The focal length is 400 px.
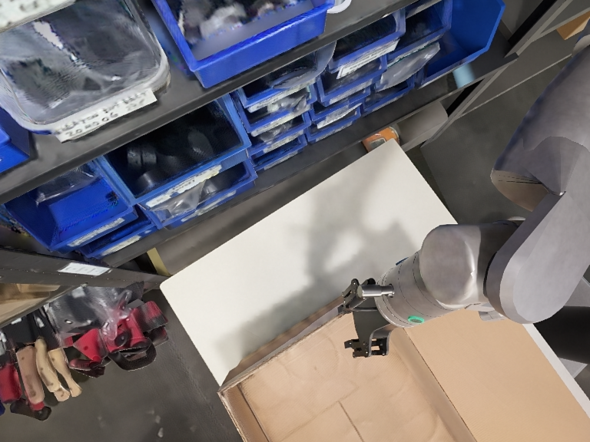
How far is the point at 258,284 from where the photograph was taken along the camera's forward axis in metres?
0.836

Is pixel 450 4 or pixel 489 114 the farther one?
pixel 489 114

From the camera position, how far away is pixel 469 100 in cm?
125.6

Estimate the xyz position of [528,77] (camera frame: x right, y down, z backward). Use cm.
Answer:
(87.4, -54.0, -148.6)

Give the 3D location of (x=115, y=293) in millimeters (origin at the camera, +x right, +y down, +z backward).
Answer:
(-486, 197, -1073)

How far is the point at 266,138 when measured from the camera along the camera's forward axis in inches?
29.63

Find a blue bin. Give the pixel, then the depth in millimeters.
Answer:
(289, 38), 400 millimeters

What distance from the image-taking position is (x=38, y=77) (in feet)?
1.142

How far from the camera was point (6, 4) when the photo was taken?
23.5 centimetres

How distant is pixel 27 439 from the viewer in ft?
4.465

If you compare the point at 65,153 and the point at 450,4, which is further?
the point at 450,4

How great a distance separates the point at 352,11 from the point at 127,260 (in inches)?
26.55

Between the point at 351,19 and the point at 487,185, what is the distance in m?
1.325

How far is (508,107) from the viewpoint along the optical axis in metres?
1.647

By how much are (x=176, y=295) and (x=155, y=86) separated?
54.8 cm

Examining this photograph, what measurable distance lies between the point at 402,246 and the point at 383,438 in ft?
1.239

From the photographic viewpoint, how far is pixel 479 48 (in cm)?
93.3

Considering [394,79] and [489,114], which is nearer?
[394,79]
